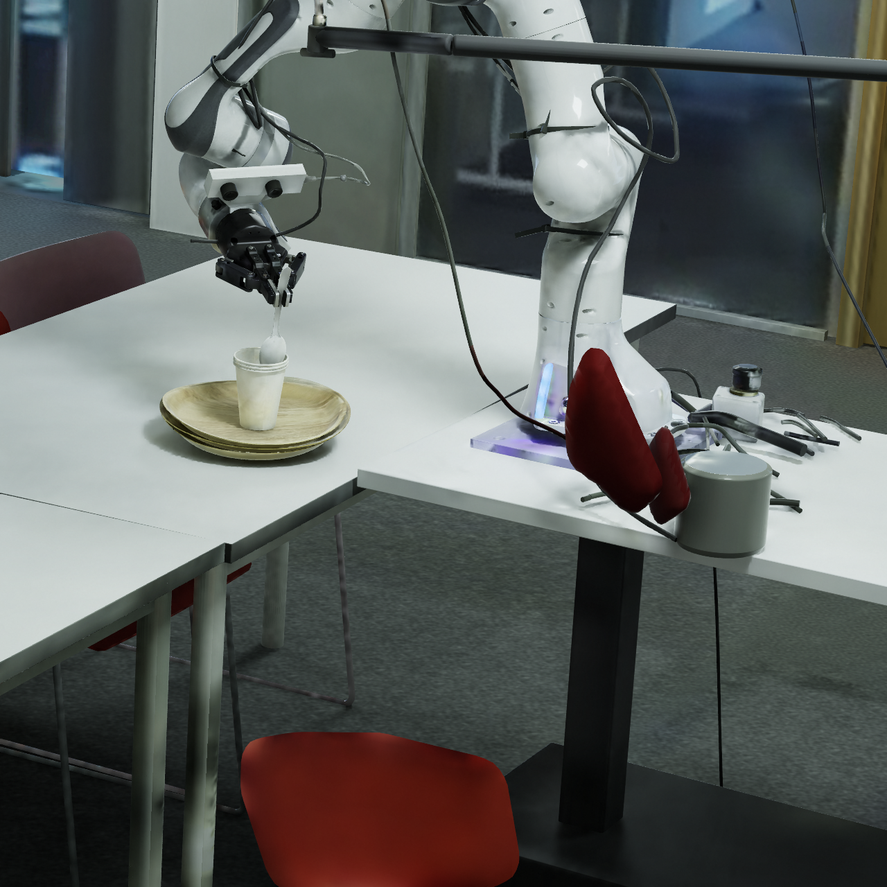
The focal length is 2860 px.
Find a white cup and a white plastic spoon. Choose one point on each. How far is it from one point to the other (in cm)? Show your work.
White cup: pixel (260, 398), depth ~ 376.9 cm
White plastic spoon: pixel (269, 349), depth ~ 376.8 cm
Difference across the image ~ 6.5 cm
Depth difference = 376.9 - 376.8 = 0.1 cm
Distance = sqrt(difference across the image**2 + depth difference**2) = sqrt(6.5**2 + 0.1**2) = 6.5 cm
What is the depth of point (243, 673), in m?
5.011
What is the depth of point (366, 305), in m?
4.577
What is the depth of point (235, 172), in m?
3.784
